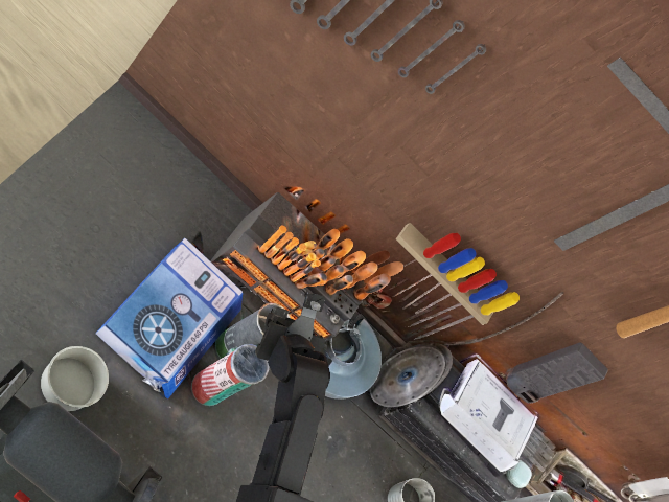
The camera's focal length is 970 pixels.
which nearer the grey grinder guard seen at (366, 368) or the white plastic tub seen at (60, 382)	the white plastic tub
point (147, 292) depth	1.74 meters
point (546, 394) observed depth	1.89 meters
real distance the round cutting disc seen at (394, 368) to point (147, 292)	0.54 meters
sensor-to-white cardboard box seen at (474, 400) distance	1.89 meters
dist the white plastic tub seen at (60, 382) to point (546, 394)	0.92 meters
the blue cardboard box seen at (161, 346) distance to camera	1.72 meters
